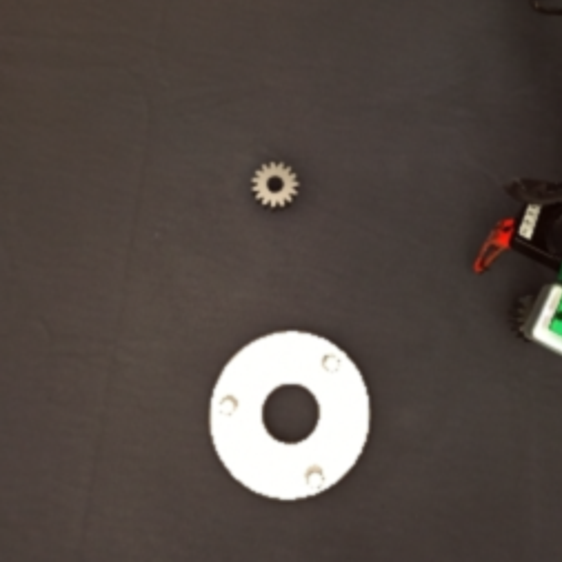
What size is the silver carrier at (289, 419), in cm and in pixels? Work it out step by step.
Real size ≈ 13.6 cm
Edges: (289, 333), (289, 497)
Size in pixels = 497 - 333 = 164 px
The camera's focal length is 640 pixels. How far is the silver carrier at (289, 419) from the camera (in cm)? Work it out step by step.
Distance from the camera = focal length · real size / size in pixels = 640 · 13.6 / 164 = 53.1 cm
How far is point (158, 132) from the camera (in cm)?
60.8
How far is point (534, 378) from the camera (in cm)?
59.1
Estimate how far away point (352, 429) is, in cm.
55.9
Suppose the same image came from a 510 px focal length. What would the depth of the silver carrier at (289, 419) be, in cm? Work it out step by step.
Distance from the camera = focal length · real size / size in pixels = 510 · 13.6 / 164 = 42.3 cm
